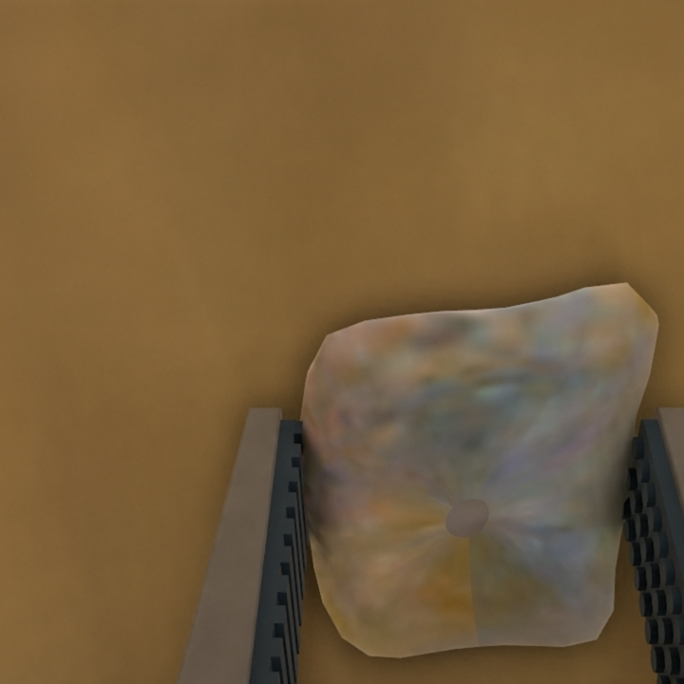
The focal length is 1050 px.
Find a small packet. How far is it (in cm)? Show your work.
Position in the image: (463, 428)
Edges: (304, 484), (631, 462)
Size in pixels = sqrt((631 - 304)**2 + (484 - 462)**2) = 328 px
Physical size ~ 4.4 cm
Distance from the camera = focal length * physical size / size in pixels = 1050 * 4.4 / 328 = 14.1 cm
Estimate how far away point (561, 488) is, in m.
0.140
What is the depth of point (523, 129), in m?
0.150
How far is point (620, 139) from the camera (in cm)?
15.0
